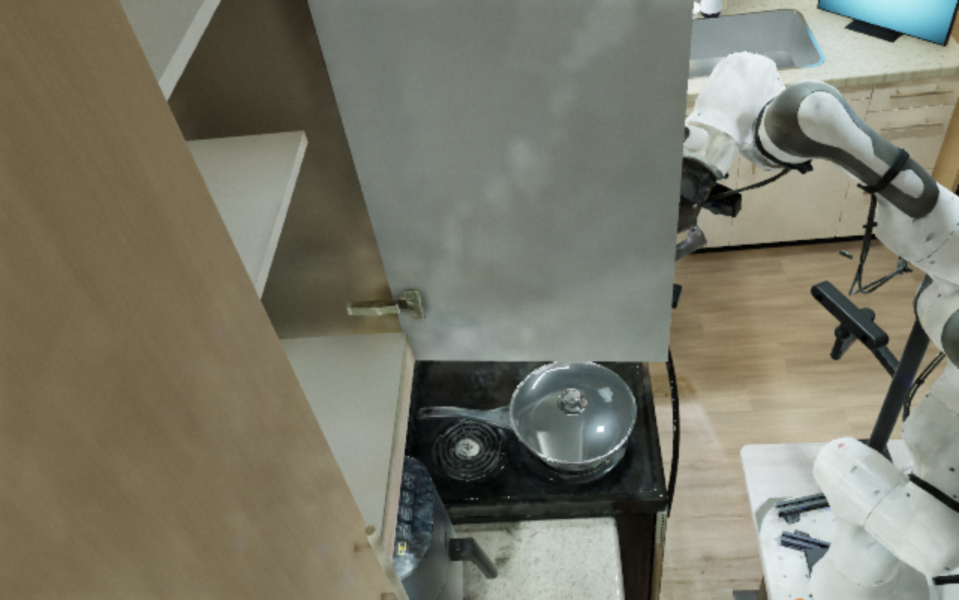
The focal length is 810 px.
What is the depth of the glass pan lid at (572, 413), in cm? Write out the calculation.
Actual size: about 27.1 cm
Endpoints: (509, 413), (636, 413)
Size in pixels = 636 - 509 = 127 px
Depth = focal length * actual size / size in pixels = 810 * 27.1 / 127 = 172.8 cm
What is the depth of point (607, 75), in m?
0.879
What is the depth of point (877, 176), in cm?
105.6
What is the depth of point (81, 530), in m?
0.385
